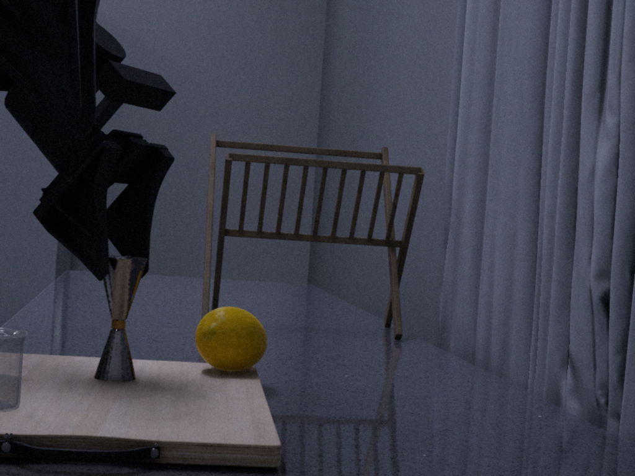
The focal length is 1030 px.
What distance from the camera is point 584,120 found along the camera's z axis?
1087 millimetres

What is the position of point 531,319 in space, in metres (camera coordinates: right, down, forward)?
(0.255, 0.097, 1.226)

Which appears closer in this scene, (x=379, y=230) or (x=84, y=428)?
(x=84, y=428)

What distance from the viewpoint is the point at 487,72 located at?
4.716 ft

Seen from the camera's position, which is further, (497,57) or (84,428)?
(497,57)

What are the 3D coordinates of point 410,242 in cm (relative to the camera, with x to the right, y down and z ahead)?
(21.1, 1.1, 231.6)

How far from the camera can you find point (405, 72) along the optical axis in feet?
8.175

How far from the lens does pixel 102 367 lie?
951 millimetres

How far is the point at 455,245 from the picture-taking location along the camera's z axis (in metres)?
1.532

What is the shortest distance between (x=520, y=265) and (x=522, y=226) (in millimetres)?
48

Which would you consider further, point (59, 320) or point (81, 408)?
point (59, 320)

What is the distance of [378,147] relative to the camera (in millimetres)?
2782

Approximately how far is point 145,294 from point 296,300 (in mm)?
327

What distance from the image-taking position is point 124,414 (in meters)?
0.804

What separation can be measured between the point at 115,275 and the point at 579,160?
50.6cm

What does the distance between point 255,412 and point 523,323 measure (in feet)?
1.617

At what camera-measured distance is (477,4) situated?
58.96 inches

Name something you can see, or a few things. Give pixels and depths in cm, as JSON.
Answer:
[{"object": "yellow lemon", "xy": [238, 334], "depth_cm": 101.9}, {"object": "silver metal jigger", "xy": [120, 360], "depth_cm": 95.1}, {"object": "wooden rack", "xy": [389, 241], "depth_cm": 167.5}]
